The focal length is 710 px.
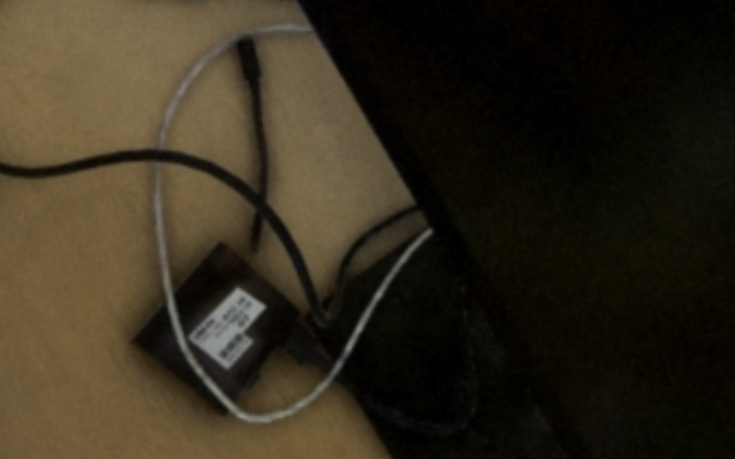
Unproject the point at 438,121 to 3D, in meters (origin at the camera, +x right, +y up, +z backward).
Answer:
(0.035, 0.053, -0.348)

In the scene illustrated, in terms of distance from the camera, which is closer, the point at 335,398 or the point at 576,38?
the point at 576,38

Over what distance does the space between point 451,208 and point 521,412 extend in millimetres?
234

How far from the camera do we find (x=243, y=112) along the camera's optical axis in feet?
1.616

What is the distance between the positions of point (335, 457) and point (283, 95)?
0.253 meters

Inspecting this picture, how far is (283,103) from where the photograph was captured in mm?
510

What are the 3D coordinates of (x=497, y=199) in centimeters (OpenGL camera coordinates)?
(6.4, 1.4, -34.5)

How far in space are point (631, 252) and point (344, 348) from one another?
226 millimetres

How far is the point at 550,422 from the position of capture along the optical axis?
0.390m

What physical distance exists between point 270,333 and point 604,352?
0.663 feet

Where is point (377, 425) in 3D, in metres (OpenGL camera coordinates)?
(0.007, -0.131, -0.477)

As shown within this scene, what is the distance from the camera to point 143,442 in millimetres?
409

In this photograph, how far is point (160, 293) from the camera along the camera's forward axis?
17.09 inches

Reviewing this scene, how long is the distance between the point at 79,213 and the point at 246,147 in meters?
0.117

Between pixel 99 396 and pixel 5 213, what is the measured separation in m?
0.115

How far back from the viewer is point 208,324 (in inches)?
16.75

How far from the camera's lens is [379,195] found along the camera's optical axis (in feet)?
1.747

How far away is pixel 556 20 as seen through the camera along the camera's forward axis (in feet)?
0.923

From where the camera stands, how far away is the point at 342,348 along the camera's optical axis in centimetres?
47.7
